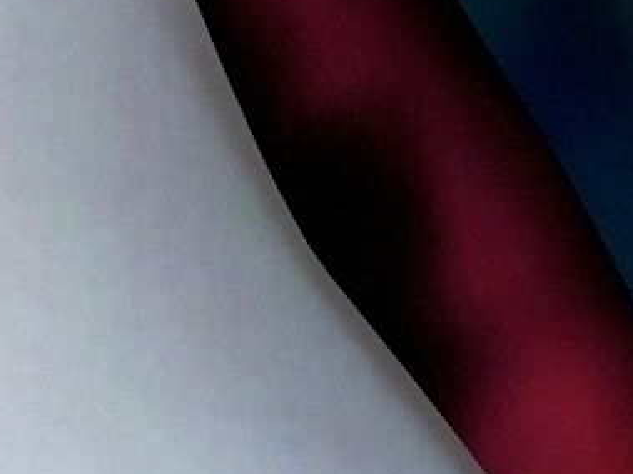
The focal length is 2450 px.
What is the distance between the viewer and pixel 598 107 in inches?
9.52

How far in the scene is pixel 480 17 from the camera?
261 mm

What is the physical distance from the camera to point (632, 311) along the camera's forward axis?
238 mm

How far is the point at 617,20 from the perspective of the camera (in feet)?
0.818

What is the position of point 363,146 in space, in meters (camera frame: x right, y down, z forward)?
(0.005, -0.010, 0.270)

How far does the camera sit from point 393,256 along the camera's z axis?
0.845 feet

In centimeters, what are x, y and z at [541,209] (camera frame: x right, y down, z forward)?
(2.3, -0.3, 25.2)

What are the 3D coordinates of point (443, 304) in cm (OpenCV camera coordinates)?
(1.3, 0.7, 25.0)

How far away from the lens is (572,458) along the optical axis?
230mm

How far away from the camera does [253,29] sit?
11.52 inches

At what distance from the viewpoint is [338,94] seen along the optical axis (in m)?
0.278

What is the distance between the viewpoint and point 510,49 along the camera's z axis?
0.255 meters
